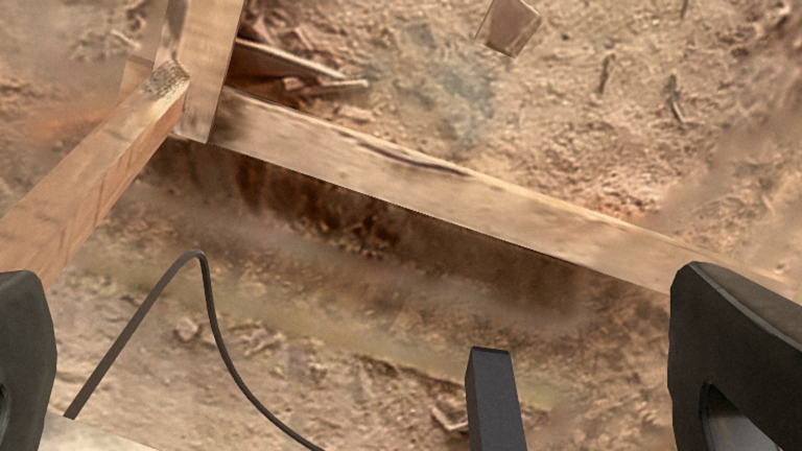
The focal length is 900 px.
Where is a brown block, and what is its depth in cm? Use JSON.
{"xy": [516, 20], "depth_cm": 80.2}
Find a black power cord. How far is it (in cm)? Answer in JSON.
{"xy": [185, 259], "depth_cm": 79.3}
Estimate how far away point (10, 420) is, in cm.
9.7
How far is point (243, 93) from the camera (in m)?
0.843
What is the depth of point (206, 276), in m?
0.908
